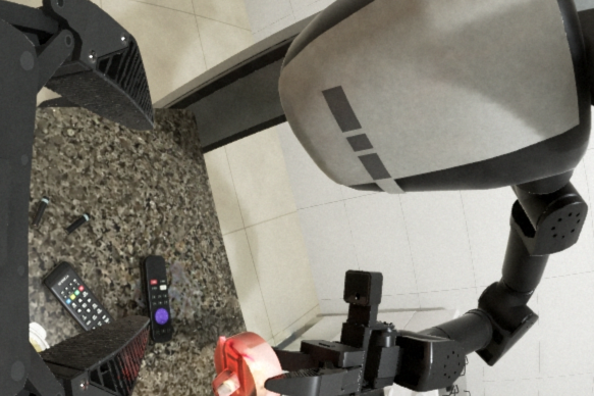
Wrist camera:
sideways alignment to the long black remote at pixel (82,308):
Left 0.224 meters.
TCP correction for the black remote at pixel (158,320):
Left 0.157 meters, down 0.141 meters.
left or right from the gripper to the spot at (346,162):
Right.
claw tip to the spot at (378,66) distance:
0.251 meters.
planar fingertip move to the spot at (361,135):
Right 0.129 meters, up 0.097 meters.
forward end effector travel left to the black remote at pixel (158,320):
0.331 meters.
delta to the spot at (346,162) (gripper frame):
Right 0.116 meters, up 0.075 meters, forward 0.251 meters.
